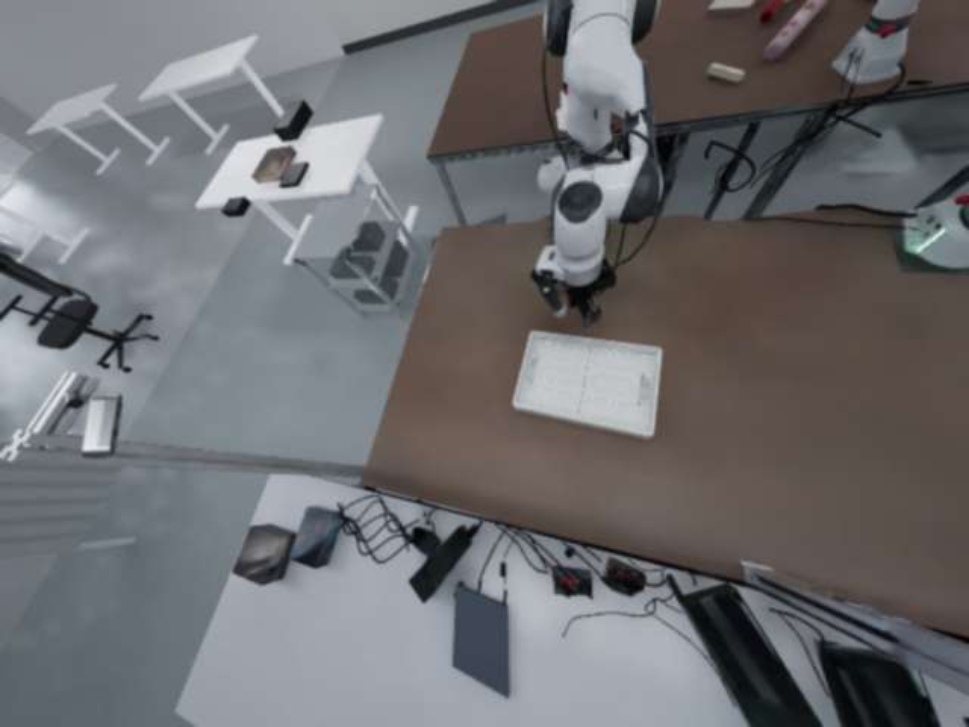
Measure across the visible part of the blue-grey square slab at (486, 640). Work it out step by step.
Physical span ≈ 14.7 cm
Edge pixels: (454, 640), (508, 640)
Apparent span = 508 − 454 = 54 px
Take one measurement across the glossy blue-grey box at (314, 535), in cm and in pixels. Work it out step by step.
Physical span ≈ 13.1 cm
Edge pixels: (298, 530), (335, 543)
Apparent span = √((335 − 298)² + (543 − 530)²) = 39 px
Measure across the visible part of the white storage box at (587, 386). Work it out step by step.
Physical span ≈ 29.4 cm
Edge pixels: (581, 425), (596, 339)
Apparent span = √((596 − 581)² + (425 − 339)²) = 87 px
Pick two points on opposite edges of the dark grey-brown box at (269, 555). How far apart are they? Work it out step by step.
Physical span ≈ 16.2 cm
Edge pixels: (242, 546), (288, 562)
Apparent span = √((288 − 242)² + (562 − 546)²) = 49 px
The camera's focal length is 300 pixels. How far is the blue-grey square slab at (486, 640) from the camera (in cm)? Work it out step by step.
Depth = focal length × physical span / apparent span = 300 × 14.7 / 54 = 81.7 cm
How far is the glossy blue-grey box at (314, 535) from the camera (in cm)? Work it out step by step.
Depth = focal length × physical span / apparent span = 300 × 13.1 / 39 = 100.8 cm
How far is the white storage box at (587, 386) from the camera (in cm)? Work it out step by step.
Depth = focal length × physical span / apparent span = 300 × 29.4 / 87 = 101.4 cm
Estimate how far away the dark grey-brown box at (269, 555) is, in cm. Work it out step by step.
Depth = focal length × physical span / apparent span = 300 × 16.2 / 49 = 99.2 cm
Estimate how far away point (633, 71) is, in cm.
49.7
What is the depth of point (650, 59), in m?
1.53
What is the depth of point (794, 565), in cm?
72.0
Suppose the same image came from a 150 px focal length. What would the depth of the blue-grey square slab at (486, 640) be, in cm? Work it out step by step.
Depth = focal length × physical span / apparent span = 150 × 14.7 / 54 = 40.8 cm
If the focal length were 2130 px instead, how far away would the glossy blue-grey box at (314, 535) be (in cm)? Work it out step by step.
Depth = focal length × physical span / apparent span = 2130 × 13.1 / 39 = 715.5 cm
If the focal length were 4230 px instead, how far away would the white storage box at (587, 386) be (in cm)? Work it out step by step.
Depth = focal length × physical span / apparent span = 4230 × 29.4 / 87 = 1429.4 cm
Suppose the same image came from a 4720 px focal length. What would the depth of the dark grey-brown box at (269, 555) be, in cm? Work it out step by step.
Depth = focal length × physical span / apparent span = 4720 × 16.2 / 49 = 1560.5 cm
